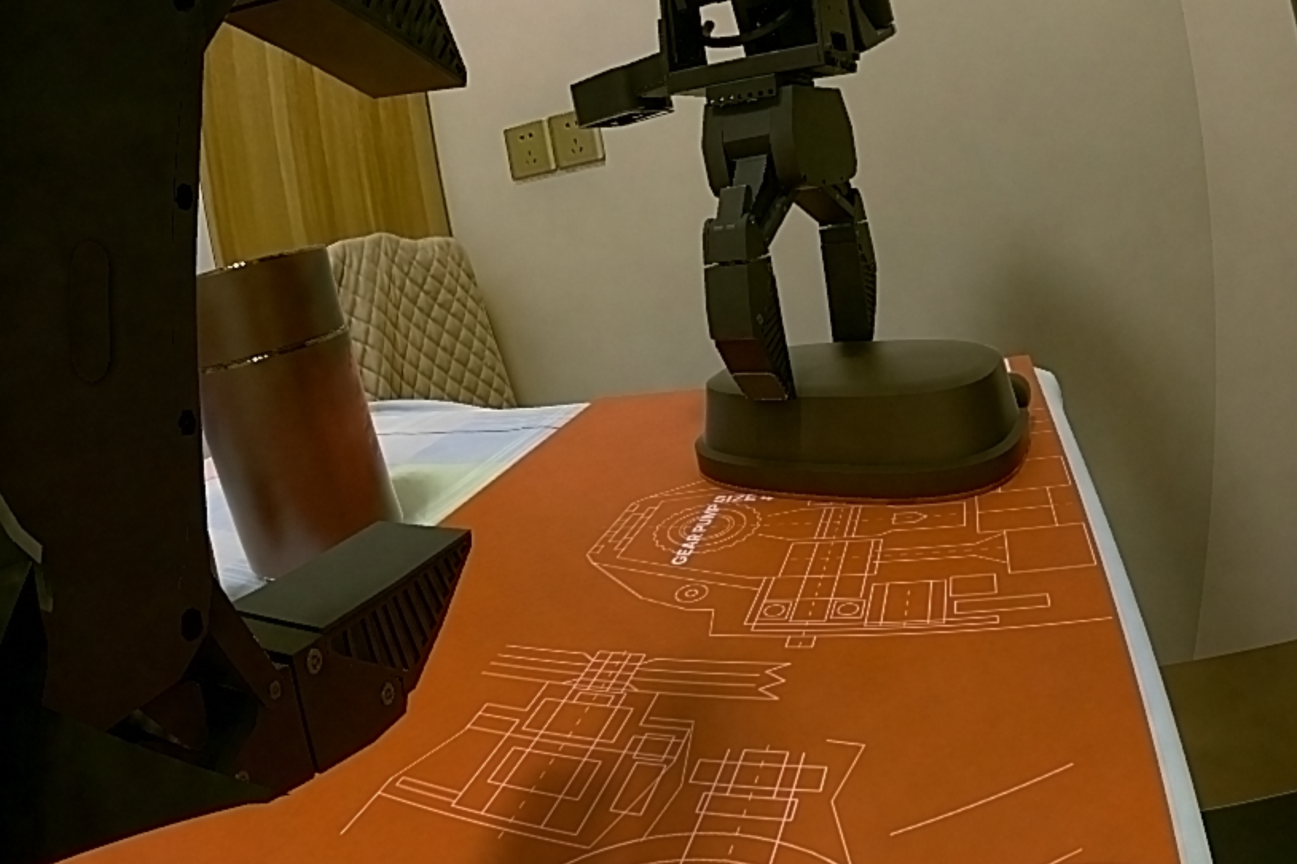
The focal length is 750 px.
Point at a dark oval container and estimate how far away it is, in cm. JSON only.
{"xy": [899, 440], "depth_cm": 36.0}
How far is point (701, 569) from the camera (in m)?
0.33
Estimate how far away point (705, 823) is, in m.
0.18
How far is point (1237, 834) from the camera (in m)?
0.45
